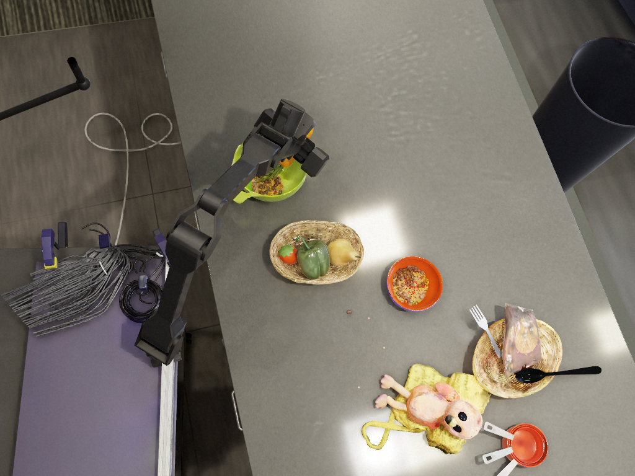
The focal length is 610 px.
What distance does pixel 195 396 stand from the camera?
2262mm

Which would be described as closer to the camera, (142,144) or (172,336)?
(172,336)

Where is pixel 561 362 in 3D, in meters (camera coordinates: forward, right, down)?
(1.473, 0.591, 0.301)

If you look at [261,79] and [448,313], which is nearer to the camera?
[448,313]

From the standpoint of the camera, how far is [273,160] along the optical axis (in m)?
1.232

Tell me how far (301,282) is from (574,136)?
4.155 ft

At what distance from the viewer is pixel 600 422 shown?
4.691 ft

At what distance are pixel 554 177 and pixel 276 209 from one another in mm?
755

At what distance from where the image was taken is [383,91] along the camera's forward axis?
1.702 m

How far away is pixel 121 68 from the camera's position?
2722mm

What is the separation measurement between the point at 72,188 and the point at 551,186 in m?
1.857

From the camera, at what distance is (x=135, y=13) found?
282.7 cm

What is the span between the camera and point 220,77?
5.509 feet

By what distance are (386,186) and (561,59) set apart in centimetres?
179.3

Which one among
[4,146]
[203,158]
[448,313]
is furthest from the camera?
[4,146]

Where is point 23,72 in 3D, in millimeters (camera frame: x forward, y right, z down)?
(2679, -1293, -728)

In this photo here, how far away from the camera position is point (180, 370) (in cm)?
219.8
